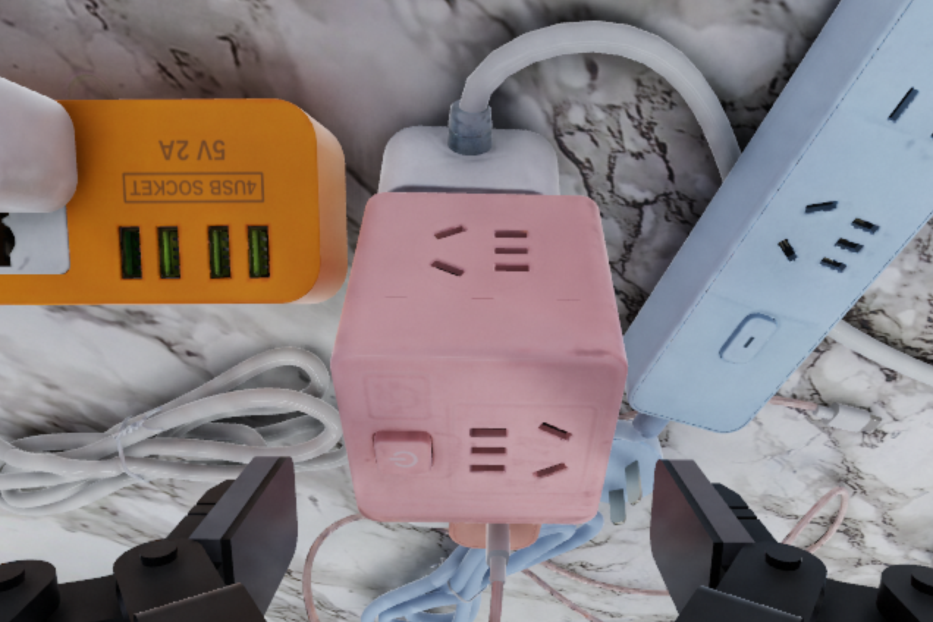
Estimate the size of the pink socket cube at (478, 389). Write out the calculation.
Actual size ~ 8.1 cm
Edges: (476, 523), (481, 193)
Apparent size = sqrt((481 - 476)**2 + (523 - 193)**2) = 330 px
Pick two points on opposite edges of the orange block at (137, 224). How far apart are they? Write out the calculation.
Actual size ~ 4.9 cm
Edges: (137, 99), (137, 304)
Apparent size = 304 - 99 = 205 px
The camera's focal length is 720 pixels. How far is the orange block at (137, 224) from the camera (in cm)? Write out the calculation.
Depth = focal length * actual size / apparent size = 720 * 4.9 / 205 = 17.2 cm
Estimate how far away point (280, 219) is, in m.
0.174
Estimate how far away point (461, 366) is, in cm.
14.0
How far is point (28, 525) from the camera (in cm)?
34.8
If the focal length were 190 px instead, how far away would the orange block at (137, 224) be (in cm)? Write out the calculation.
Depth = focal length * actual size / apparent size = 190 * 4.9 / 205 = 4.5 cm
